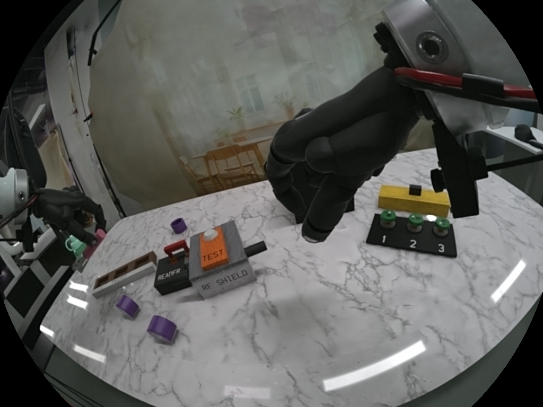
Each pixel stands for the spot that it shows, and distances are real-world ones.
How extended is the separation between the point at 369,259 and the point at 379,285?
57 millimetres

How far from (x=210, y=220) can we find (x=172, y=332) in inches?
14.18

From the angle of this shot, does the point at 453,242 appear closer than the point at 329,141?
No

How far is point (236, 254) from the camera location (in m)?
0.315

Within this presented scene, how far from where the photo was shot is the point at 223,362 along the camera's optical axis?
0.673 feet

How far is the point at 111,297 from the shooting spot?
34.4 centimetres

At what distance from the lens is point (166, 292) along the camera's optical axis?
0.332m

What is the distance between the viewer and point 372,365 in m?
0.156

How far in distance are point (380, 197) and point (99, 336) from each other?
71.0 centimetres

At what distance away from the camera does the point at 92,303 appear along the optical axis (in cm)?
32.6

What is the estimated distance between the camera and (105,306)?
1.036 feet

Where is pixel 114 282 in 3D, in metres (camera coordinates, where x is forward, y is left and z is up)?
(0.362, 0.400, -0.201)

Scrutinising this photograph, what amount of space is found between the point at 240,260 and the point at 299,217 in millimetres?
185

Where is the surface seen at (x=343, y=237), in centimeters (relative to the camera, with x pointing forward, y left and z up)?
(37.1, -14.4, -6.7)

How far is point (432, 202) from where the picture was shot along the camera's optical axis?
32.4 centimetres

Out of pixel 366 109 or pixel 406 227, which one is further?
pixel 406 227

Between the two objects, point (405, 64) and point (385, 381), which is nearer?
point (405, 64)
